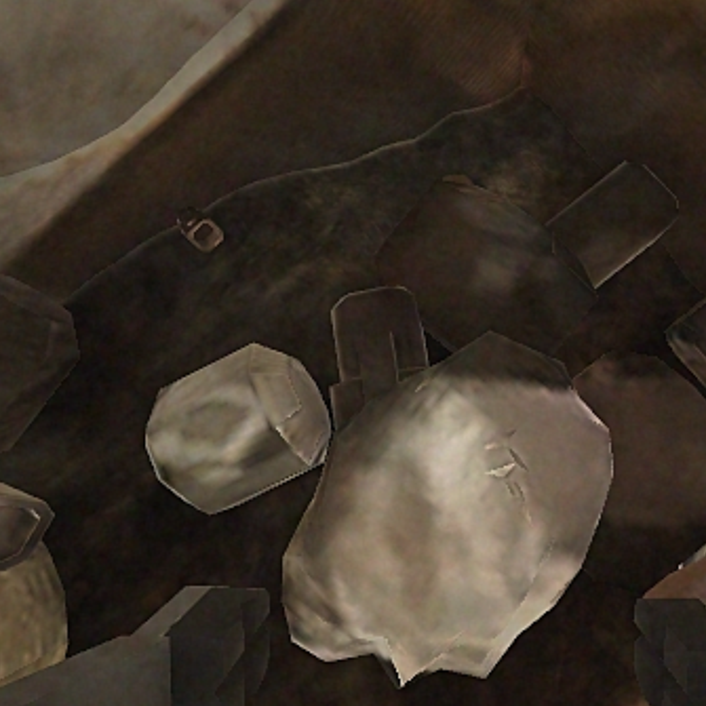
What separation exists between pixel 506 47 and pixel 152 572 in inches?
9.45

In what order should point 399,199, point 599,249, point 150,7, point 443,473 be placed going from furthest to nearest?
1. point 399,199
2. point 599,249
3. point 150,7
4. point 443,473

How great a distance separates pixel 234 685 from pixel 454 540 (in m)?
0.044

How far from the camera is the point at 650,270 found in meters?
0.180

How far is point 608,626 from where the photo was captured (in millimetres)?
133

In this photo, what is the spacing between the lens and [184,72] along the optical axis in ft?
0.421

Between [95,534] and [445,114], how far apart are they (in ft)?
0.701

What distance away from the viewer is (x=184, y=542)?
0.142 metres

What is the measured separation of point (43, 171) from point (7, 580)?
9.8cm

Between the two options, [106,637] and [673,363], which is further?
[673,363]

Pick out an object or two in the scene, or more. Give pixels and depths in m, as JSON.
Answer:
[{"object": "dark rectangular block", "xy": [626, 205], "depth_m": 0.152}]

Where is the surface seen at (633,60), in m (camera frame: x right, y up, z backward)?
(0.098, 0.101, -0.141)

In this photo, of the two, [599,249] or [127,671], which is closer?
[127,671]

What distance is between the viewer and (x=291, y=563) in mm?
95

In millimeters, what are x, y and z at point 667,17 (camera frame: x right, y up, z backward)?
(95, 100, -121)

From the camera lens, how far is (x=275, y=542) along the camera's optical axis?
0.429 feet

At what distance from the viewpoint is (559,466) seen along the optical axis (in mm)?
84

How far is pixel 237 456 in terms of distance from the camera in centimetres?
8.7
